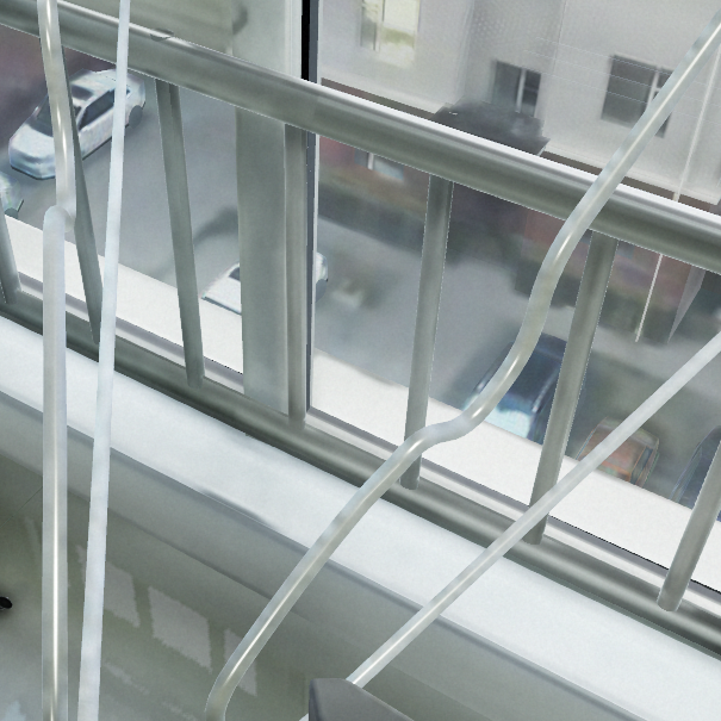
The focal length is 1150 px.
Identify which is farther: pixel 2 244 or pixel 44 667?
pixel 2 244

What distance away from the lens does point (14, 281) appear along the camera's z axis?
1.283 m

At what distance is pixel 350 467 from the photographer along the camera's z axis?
1159mm

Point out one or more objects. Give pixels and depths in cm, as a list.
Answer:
- metal balcony railing (399, 136): 86.2 cm

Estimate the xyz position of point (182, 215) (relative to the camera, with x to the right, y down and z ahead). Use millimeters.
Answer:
(-164, -134, 1057)

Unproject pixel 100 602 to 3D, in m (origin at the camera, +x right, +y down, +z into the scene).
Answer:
(-0.037, 0.035, 0.162)

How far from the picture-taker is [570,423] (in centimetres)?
96.7

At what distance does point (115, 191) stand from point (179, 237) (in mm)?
844

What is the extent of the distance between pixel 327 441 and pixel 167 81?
0.394 m

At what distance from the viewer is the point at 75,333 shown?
1.276 metres

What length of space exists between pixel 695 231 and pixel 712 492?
0.242 meters

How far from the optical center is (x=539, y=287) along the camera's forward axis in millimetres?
148

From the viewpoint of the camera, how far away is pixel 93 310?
1.223 meters

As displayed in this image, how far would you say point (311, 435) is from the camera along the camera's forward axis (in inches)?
45.87

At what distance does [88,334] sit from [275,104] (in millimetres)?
465

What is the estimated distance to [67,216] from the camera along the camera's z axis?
0.484 ft

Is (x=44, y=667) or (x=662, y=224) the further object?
(x=662, y=224)
